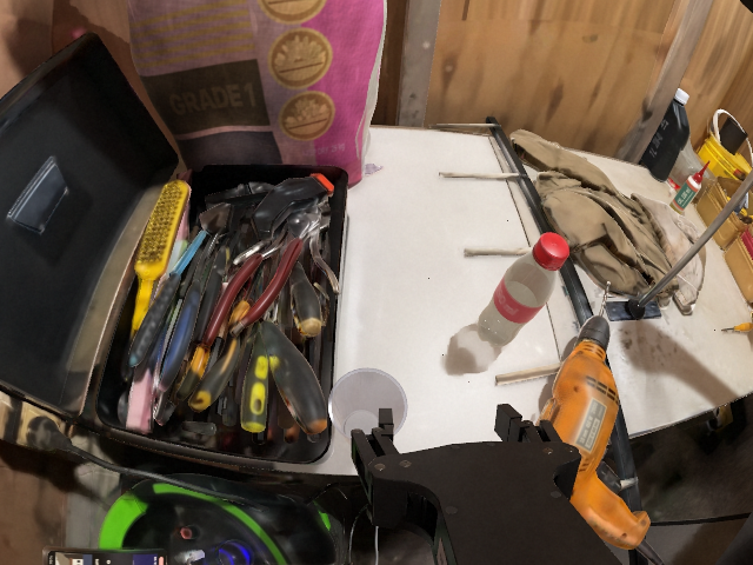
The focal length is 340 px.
sideways move needed to align with the spot at [235, 487]? I need it in cm.
Answer:
17.5cm to the left
sideways move needed to align with the dark grey-green screwdriver at [305, 410]? I need it in cm.
Answer:
9.1cm to the left
sideways move needed to align with the yellow wire brush at [173, 207]? I need it in cm.
Answer:
29.0cm to the left
sideways move needed to align with the clear water bottle at [500, 328]? I need it in cm.
Answer:
9.6cm to the right
sideways move needed to align with the spot at [601, 467]? I need it in cm.
Answer:
19.9cm to the right
